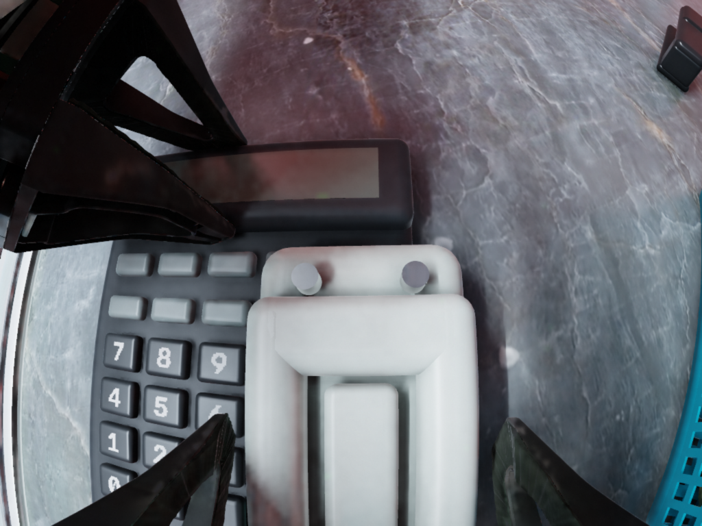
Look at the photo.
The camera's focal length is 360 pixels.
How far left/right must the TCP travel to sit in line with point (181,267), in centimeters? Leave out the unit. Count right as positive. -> -6.8
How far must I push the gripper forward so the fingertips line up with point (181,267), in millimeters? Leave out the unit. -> 45
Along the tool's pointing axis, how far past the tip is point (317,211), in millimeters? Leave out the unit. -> 54
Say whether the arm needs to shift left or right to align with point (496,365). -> right
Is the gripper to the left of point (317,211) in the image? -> Nope.
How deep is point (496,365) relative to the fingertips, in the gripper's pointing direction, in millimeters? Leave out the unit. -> 34
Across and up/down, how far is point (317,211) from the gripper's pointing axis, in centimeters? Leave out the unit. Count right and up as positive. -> [-1.8, 4.7]
